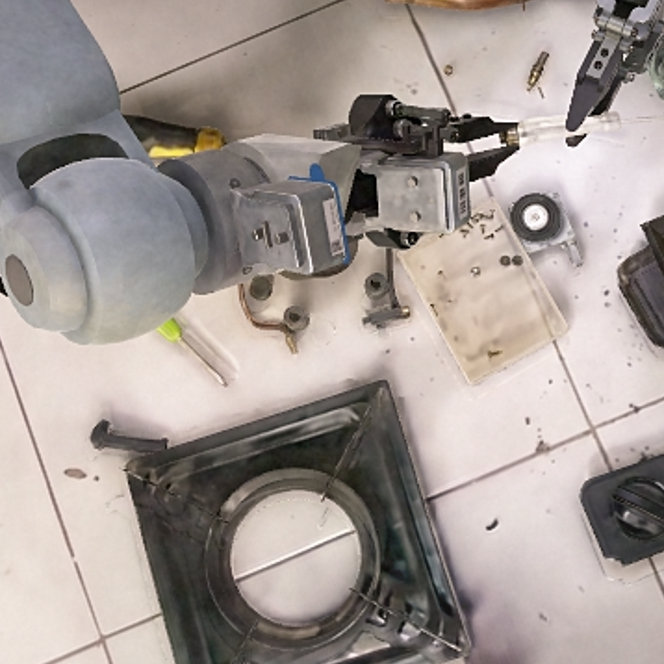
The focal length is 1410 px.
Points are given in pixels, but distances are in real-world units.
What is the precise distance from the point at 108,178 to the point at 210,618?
50.6 centimetres

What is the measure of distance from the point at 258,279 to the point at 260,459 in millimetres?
142

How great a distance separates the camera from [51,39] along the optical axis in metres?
0.736

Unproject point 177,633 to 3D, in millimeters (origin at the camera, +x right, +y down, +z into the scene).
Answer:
(-118, 230, 1093)

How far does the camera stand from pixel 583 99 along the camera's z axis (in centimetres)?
87.8

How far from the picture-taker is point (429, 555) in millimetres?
1077

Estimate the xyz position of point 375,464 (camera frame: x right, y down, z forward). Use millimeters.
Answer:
(34, 103, 1107)

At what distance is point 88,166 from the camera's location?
2.309 feet

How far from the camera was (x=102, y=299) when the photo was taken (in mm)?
685

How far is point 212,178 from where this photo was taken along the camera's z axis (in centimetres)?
73.0

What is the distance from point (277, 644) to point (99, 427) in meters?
0.220

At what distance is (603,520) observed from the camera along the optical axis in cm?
106.0

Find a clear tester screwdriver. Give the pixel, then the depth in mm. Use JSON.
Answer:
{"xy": [549, 132], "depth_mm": 890}

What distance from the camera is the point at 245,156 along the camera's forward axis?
2.508 feet

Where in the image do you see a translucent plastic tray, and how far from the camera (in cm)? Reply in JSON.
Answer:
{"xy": [501, 297], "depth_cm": 111.5}

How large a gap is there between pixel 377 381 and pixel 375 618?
0.181 meters
